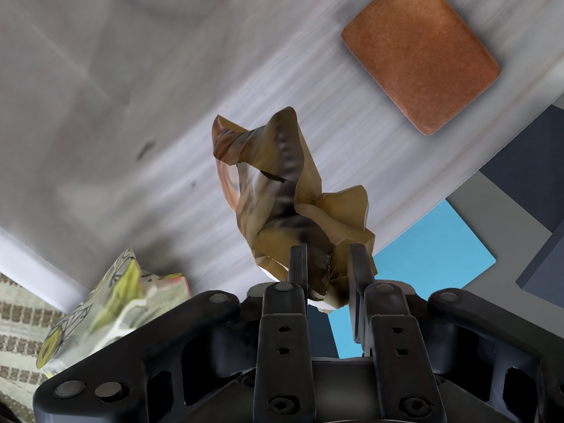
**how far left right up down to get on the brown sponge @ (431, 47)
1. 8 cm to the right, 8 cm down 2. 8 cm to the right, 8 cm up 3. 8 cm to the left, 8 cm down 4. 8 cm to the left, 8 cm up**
2.

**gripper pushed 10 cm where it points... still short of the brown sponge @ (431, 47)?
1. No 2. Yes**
2.

